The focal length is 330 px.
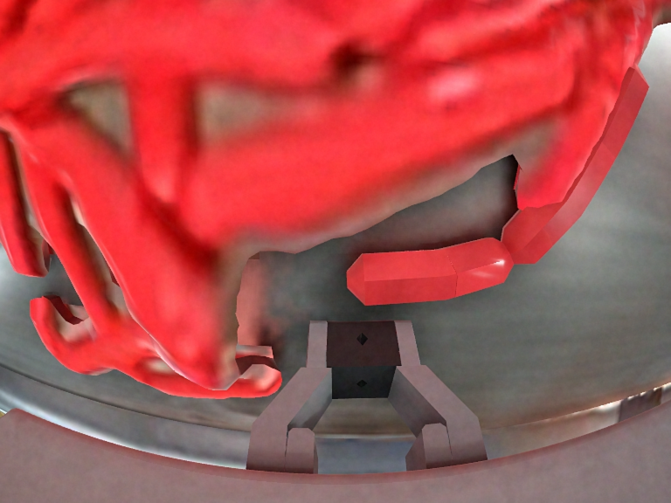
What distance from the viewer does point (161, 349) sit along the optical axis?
8.6 centimetres

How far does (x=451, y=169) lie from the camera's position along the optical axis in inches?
2.76

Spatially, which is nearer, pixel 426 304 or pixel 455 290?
pixel 455 290

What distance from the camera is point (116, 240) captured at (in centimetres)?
6.9

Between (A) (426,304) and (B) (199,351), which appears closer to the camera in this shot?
(B) (199,351)

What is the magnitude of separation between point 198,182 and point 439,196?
6.1 cm

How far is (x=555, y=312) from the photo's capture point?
10.8cm

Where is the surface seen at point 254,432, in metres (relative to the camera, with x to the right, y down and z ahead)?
(-0.017, 0.039, 0.063)

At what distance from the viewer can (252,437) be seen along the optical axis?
0.062 m

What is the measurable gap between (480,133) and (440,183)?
0.050 feet

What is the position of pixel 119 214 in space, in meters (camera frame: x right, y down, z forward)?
(-0.052, -0.009, 0.069)

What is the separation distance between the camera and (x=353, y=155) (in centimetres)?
6.7

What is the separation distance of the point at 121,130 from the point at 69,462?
7.7cm

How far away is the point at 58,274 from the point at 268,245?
96 millimetres

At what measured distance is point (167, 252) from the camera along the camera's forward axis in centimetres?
7.4

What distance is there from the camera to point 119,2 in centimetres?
4.9
